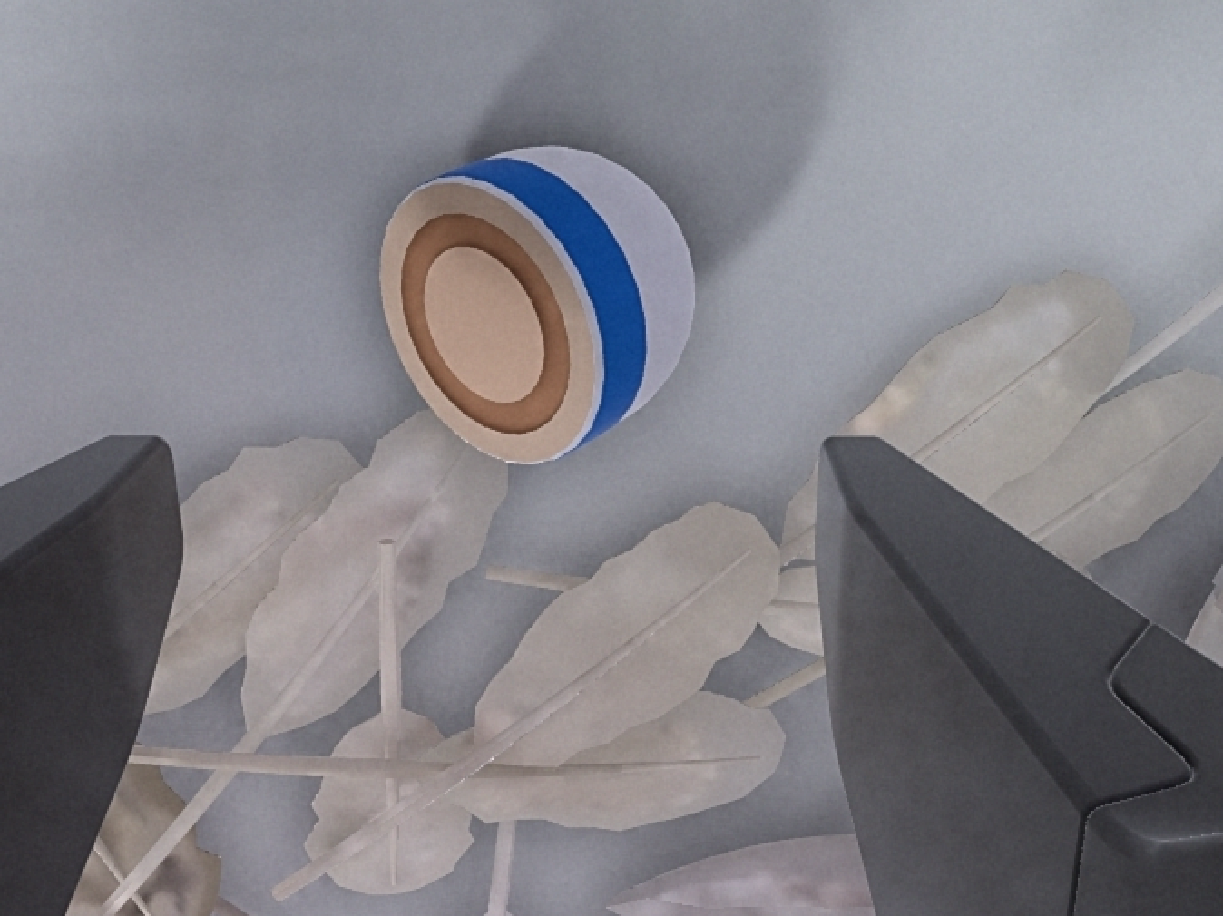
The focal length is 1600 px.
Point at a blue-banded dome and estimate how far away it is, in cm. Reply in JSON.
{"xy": [567, 345], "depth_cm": 13.3}
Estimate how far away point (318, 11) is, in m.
0.15
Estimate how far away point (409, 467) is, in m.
0.16
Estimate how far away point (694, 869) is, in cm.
17.1
